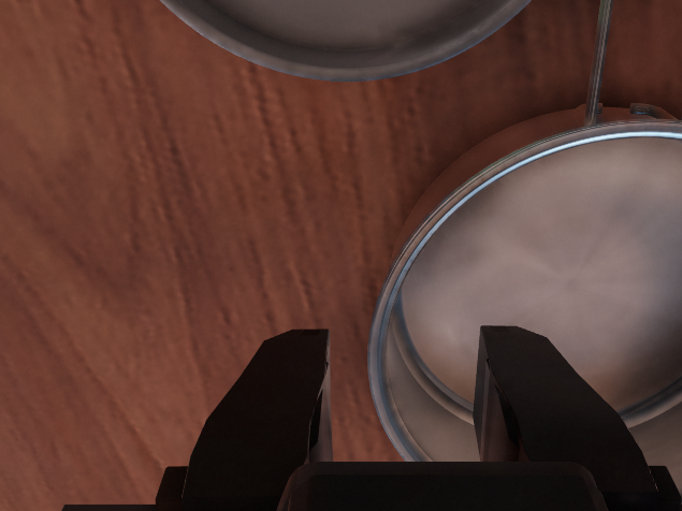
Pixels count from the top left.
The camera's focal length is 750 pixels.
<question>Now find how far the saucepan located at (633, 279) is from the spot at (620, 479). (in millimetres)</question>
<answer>88</answer>
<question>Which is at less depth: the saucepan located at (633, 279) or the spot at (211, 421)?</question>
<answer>spot at (211, 421)</answer>
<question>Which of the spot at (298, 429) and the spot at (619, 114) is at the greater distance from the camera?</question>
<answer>spot at (619, 114)</answer>
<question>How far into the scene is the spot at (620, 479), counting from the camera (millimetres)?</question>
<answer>96</answer>
